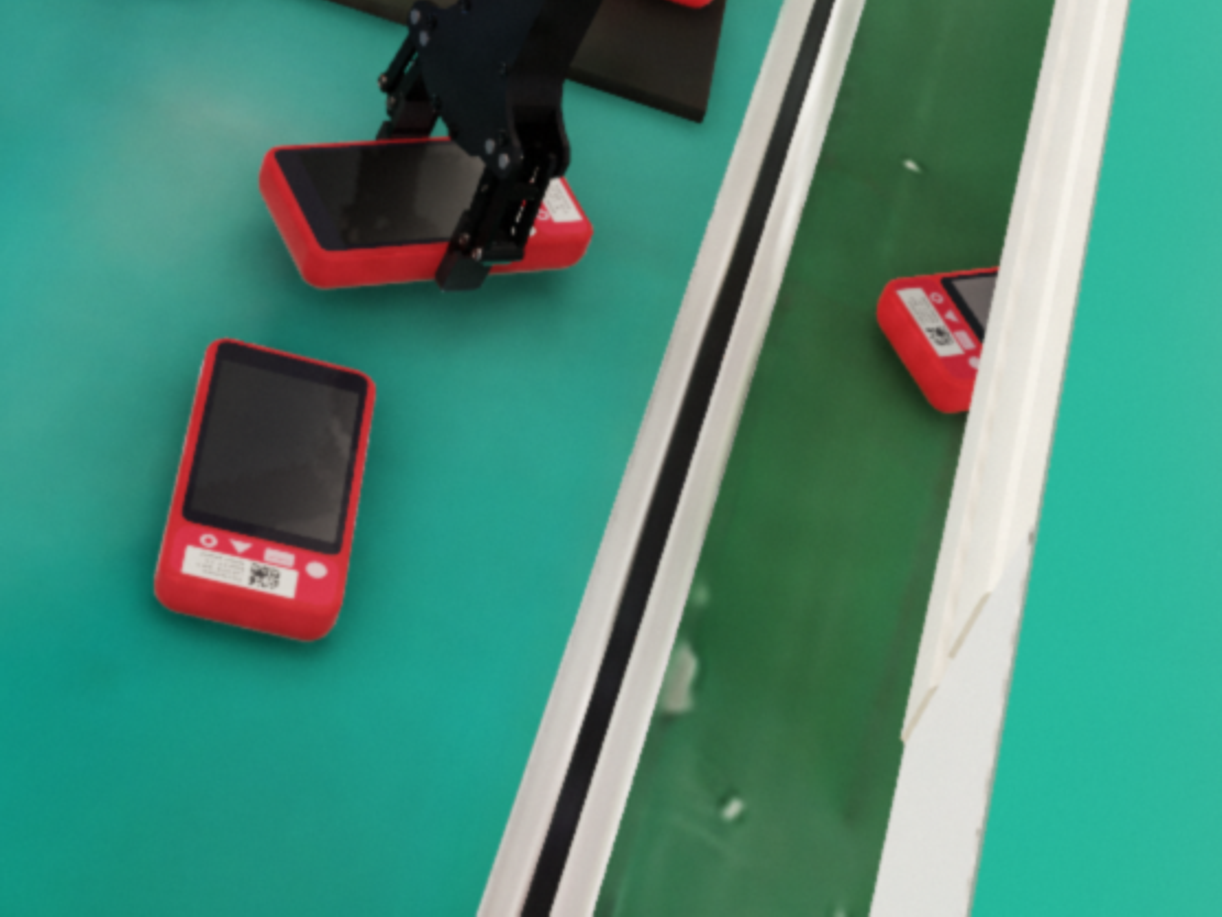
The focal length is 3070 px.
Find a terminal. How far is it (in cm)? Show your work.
Pixel: (258, 487)
Edges: (178, 470), (356, 510)
Size in pixels = sqrt((356 - 178)**2 + (510 - 470)**2) = 182 px
True size ~ 6.2 cm
Distance from the camera = focal length * true size / size in pixels = 3070 * 6.2 / 182 = 104.6 cm
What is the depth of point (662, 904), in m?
1.01
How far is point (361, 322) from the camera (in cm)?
116.7
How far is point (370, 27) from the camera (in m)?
1.29
